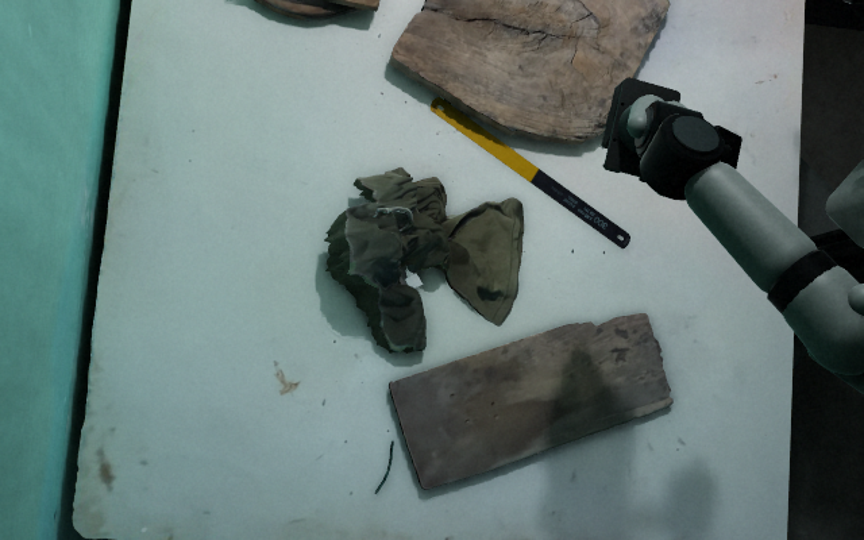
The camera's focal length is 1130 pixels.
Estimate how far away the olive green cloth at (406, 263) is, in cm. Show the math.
Physical size ≈ 26.9 cm
Edge pixels: (324, 241), (518, 293)
Size in the image = sqrt((518 - 324)^2 + (293 - 241)^2) = 201 px
Distance = focal length * physical size / size in the image = 1130 * 26.9 / 201 = 151.2 cm
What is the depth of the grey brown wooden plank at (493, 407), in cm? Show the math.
Physical size ≈ 36.3 cm
Edge pixels: (403, 437), (659, 354)
Size in the image = sqrt((659 - 403)^2 + (437 - 354)^2) = 269 px
Distance = focal length * physical size / size in the image = 1130 * 36.3 / 269 = 152.5 cm
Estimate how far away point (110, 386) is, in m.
1.43
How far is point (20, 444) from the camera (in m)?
1.18
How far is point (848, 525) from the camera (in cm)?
227.4
